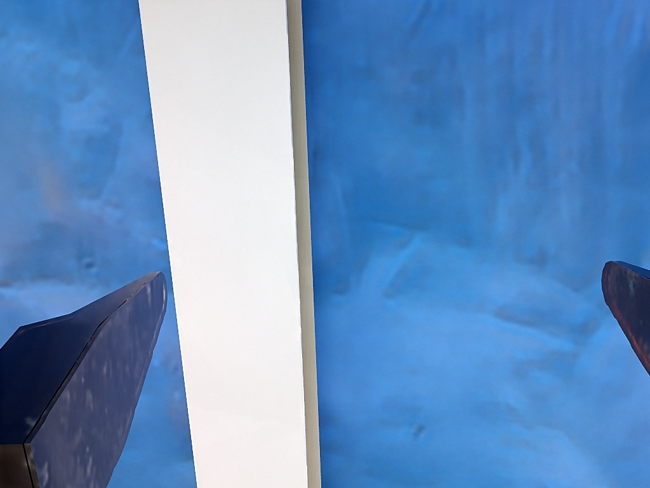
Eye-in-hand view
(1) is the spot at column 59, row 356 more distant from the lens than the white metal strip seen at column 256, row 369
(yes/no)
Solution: No
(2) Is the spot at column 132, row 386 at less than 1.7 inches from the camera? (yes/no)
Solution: No
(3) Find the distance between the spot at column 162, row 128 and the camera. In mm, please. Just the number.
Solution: 225
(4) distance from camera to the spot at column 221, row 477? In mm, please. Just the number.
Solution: 279
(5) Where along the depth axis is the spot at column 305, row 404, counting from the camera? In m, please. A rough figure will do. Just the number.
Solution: 0.29
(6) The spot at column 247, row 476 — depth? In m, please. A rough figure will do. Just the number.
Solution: 0.28
